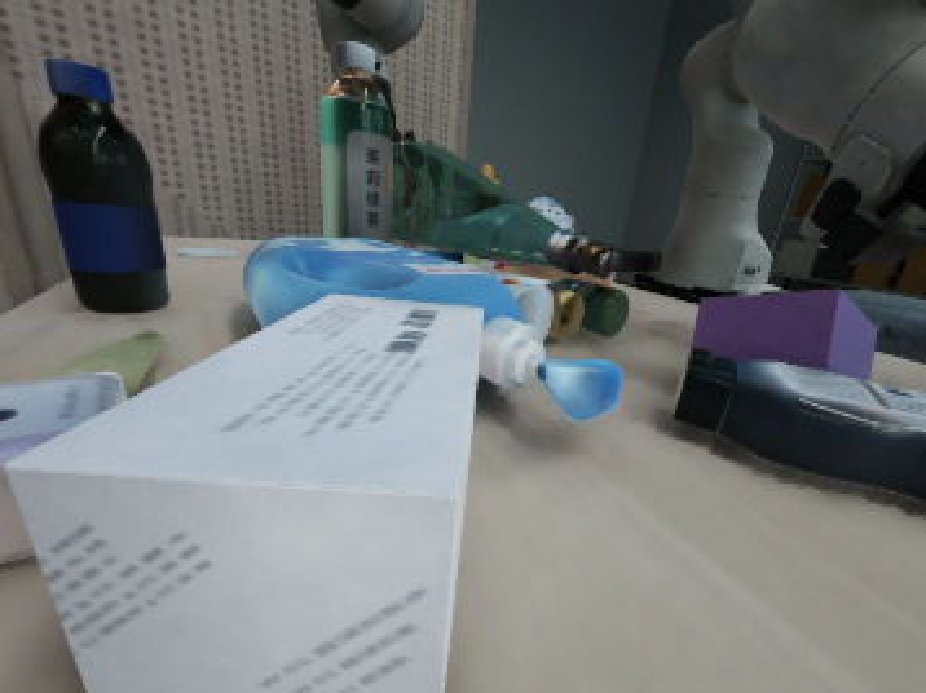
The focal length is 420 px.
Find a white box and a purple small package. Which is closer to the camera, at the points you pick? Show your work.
White box: at (247, 546), depth ≈ 6.4 cm
Purple small package: at (766, 334), depth ≈ 21.9 cm
Comparison: 6.4 < 21.9
Closer to the camera: white box
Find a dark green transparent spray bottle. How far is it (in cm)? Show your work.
Pixel: (446, 213)
Edges: (465, 252), (479, 171)
Size in the image = √((479 - 465)² + (252 - 171)²) = 82 px
Real size ≈ 7.8 cm
Distance from the camera = focal length × real size / size in the image = 420 × 7.8 / 82 = 40.0 cm
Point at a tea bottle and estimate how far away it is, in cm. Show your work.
Pixel: (363, 115)
Edges: (321, 155), (393, 155)
Size in the image = 393 - 321 = 72 px
Real size ≈ 6.0 cm
Distance from the camera = focal length × real size / size in the image = 420 × 6.0 / 72 = 35.0 cm
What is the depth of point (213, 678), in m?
0.074
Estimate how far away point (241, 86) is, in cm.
83.9
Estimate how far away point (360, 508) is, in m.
0.061
